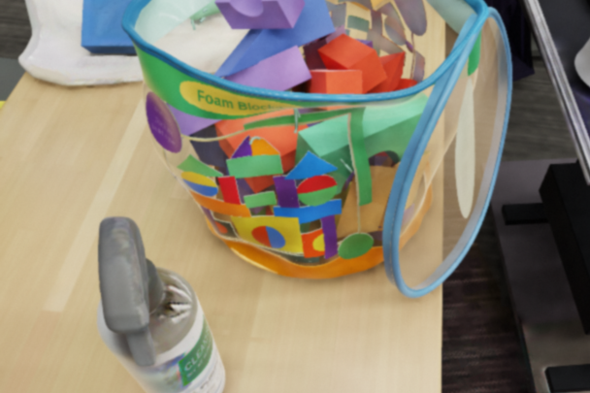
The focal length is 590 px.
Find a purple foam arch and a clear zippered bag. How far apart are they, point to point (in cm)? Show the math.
Purple foam arch: pixel (273, 5), depth ≈ 56.8 cm
Clear zippered bag: pixel (268, 160), depth ≈ 53.5 cm
Difference in the image plane ≈ 14.9 cm
Depth difference = 56.8 - 53.5 = 3.3 cm
Straight-line distance = √(difference in the image plane² + depth difference²) = √(14.9² + 3.3²) = 15.3 cm
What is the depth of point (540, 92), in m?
2.32
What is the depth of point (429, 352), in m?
0.61
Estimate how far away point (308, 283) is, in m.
0.65
